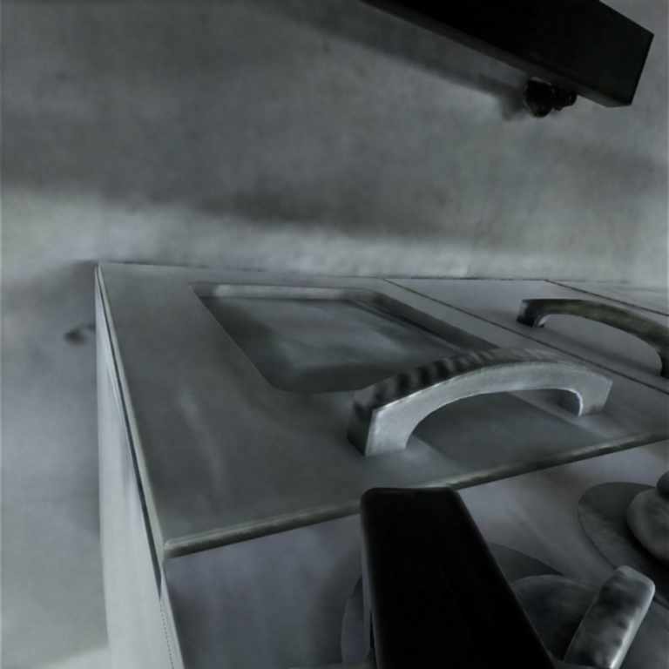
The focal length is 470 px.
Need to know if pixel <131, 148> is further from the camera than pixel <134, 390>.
Yep.

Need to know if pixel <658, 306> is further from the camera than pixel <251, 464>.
Yep.

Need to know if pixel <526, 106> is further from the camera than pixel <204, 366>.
Yep.

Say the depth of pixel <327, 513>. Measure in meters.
0.12 m or so.

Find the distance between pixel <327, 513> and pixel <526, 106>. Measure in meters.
They're about 0.54 m apart.

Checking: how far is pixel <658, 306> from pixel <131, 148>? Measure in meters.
Looks like 0.54 m.

